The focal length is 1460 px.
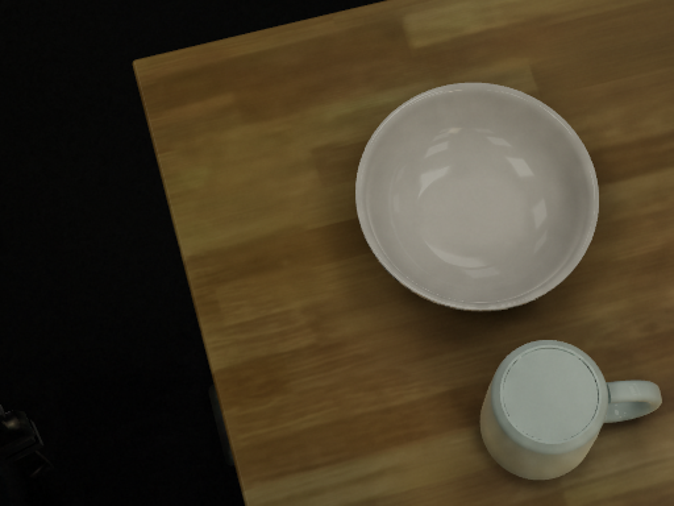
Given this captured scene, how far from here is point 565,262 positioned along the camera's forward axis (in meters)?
0.931

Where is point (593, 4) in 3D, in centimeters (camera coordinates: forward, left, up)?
(103.9, -18.2, 17.7)

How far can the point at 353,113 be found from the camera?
1008mm

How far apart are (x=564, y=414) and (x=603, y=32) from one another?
0.311 metres

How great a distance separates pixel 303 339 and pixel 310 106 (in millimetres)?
167

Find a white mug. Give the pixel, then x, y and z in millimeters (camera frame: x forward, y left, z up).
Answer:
(552, 423), at (853, -126, -100)

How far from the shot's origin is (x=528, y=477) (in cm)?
92.0

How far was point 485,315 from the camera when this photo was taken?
962 millimetres

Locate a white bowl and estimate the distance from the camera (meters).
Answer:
(474,241), 0.973 meters

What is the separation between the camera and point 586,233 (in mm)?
932

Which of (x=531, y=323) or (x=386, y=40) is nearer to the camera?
(x=531, y=323)

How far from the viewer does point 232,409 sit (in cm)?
94.0

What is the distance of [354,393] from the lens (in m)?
0.944

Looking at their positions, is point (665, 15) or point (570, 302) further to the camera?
point (665, 15)

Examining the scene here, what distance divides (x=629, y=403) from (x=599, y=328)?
0.184 ft

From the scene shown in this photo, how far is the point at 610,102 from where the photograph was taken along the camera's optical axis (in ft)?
3.326

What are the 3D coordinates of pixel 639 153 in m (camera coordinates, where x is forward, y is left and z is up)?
(1.002, -0.207, 0.068)

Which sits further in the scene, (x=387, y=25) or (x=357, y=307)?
(x=387, y=25)

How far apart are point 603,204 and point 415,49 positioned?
0.171 m
